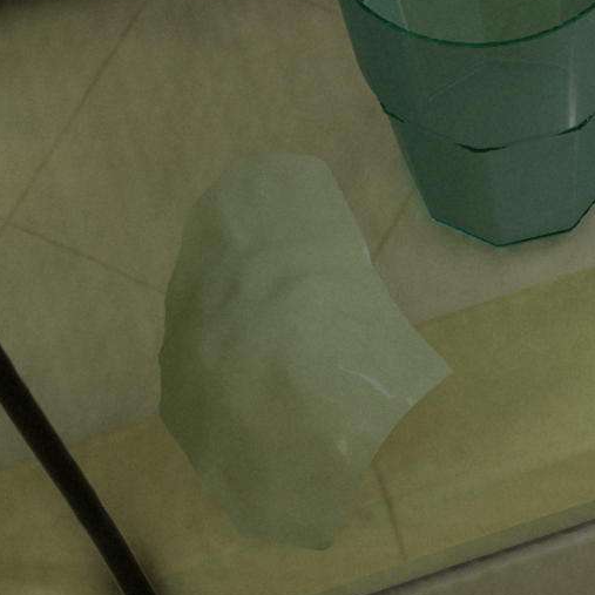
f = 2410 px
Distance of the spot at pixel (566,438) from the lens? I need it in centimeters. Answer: 69.2 centimeters.
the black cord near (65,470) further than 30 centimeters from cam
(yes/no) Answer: Yes.
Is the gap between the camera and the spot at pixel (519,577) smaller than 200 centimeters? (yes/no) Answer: Yes.
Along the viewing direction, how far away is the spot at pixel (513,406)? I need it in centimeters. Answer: 69.7 centimeters.
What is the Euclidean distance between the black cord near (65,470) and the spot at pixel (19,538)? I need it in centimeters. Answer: 8.2 centimeters.
